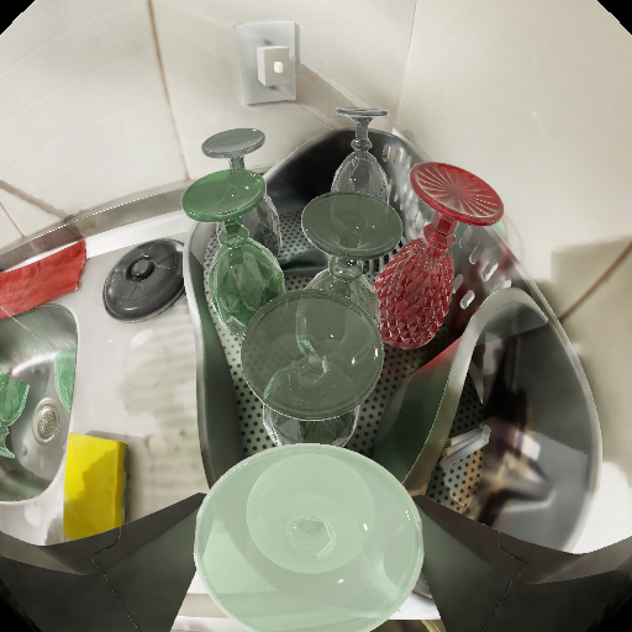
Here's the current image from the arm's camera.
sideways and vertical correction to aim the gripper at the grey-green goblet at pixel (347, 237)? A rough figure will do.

Right: 1 inch, then up: 4 inches

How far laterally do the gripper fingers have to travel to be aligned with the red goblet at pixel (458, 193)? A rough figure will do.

Right: 4 inches

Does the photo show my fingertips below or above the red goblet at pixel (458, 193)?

Below

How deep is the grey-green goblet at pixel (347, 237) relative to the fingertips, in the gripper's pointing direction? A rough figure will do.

3 inches

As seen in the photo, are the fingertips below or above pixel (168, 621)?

Above

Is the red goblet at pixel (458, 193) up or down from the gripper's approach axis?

Up

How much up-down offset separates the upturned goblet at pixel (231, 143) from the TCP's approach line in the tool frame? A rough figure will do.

Up: 9 inches

